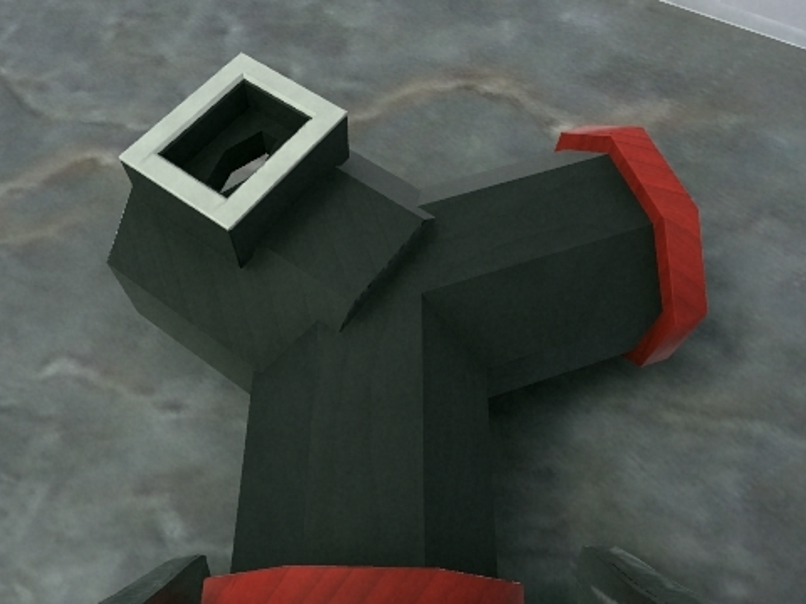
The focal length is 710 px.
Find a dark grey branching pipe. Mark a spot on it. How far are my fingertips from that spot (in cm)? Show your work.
Where the fingertips would meet: pixel (396, 542), depth ≈ 12.0 cm
Dark grey branching pipe: pixel (388, 292), depth ≈ 11.8 cm
Forward = object depth - fingertip depth = 11.8 - 12.0 = -0.2 cm
Right of the fingertips ≈ -0.1 cm
Down from the fingertips ≈ -4.2 cm
Total distance = √(forward² + right² + down²) = √((-0.2)² + (-0.1)² + (-4.2)²) = 4.2 cm
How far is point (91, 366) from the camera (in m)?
0.16
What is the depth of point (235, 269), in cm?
12.1
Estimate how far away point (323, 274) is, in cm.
11.5
